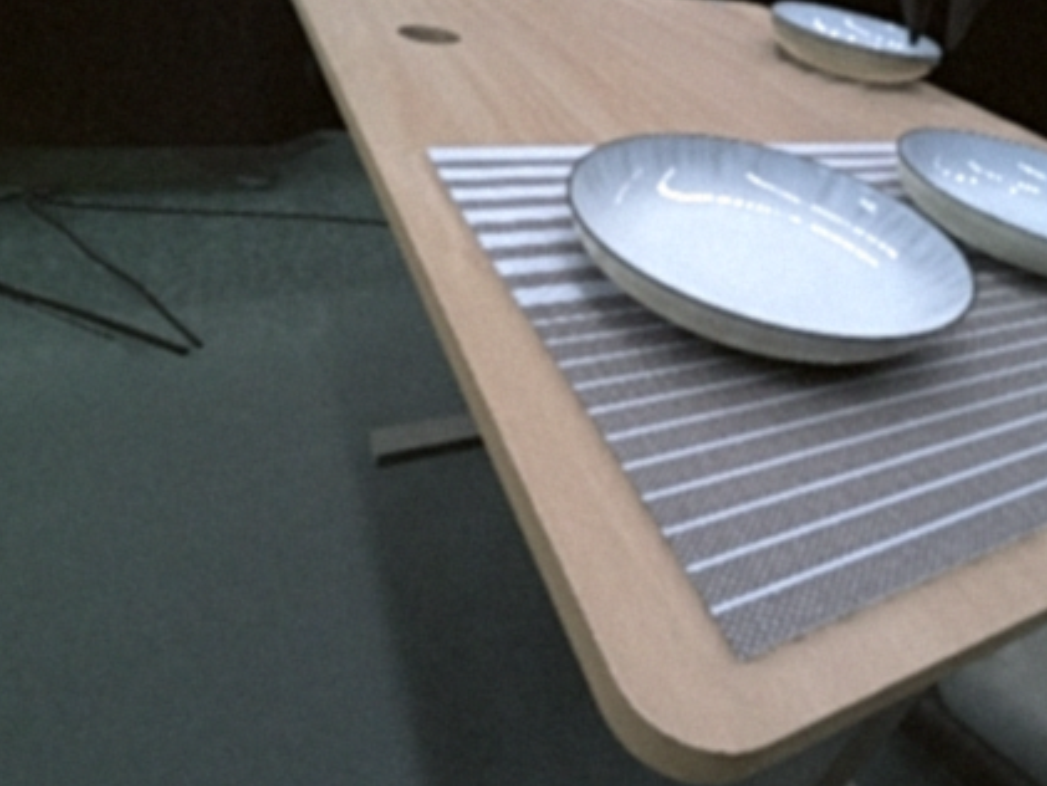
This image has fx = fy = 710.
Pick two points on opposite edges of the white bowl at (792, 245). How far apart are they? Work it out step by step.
True span: about 17.6 cm
Edge pixels: (567, 184), (964, 317)
Span in pixels = sqrt((964 - 567)^2 + (317 - 184)^2) = 419 px
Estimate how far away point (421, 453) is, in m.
1.070
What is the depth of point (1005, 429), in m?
0.270
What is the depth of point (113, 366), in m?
1.117
